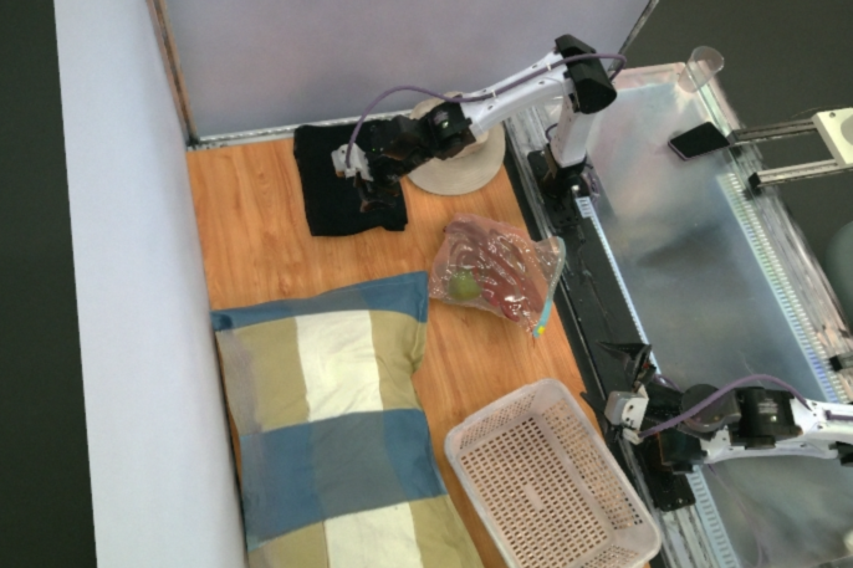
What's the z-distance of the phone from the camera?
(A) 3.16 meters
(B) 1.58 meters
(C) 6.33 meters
(B)
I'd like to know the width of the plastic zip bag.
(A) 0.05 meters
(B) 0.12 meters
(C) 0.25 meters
(C)
